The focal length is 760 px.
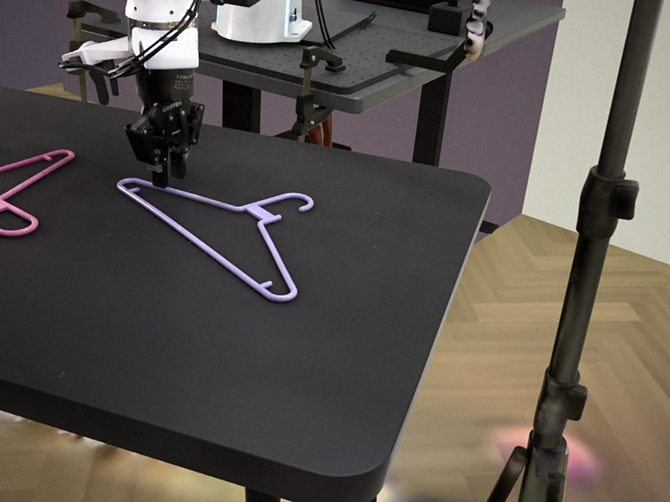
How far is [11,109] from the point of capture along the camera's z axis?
1.313 meters

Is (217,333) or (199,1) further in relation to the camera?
(199,1)

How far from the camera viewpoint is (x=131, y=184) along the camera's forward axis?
1.078m

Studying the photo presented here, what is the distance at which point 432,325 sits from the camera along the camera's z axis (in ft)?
2.669

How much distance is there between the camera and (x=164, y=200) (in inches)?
40.87

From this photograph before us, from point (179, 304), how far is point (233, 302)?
0.057 metres

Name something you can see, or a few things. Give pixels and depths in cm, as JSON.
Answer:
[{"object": "purple coat hanger", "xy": [260, 212], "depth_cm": 101.2}, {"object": "pink coat hanger", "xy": [14, 190], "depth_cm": 102.1}, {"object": "tall thin pole", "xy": [595, 214], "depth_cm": 56.2}]

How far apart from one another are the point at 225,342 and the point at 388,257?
0.265 meters

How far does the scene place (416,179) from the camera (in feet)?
3.815

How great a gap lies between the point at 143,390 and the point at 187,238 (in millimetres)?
295

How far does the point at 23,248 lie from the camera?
0.899 metres

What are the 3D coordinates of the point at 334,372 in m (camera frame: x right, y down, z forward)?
(0.000, 0.118, 0.730)

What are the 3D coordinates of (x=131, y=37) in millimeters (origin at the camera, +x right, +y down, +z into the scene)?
(-251, -263, 932)

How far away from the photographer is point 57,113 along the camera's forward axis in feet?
4.304

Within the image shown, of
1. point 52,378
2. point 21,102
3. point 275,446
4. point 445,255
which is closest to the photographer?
point 275,446

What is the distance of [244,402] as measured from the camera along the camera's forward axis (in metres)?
0.683

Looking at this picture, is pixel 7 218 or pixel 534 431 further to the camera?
pixel 7 218
